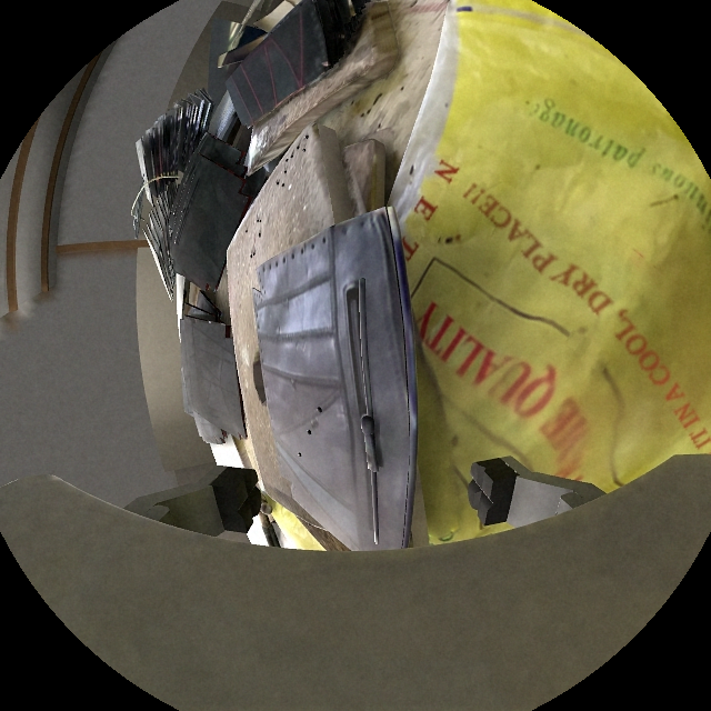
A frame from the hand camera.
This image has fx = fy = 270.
Q1. Depth of the flat rectangular slab seen at (x=362, y=179) from the viewer? Round it.
A1. Its depth is about 17 cm.

Q2. Determine whether the spot at (x=501, y=268) is positioned at a distance of less than 29 cm from the camera. (yes/no)
A2. yes

Q3. Which lies at the greater depth: the spot at (x=440, y=509) or the spot at (x=360, y=452)?
A3. The spot at (x=440, y=509).

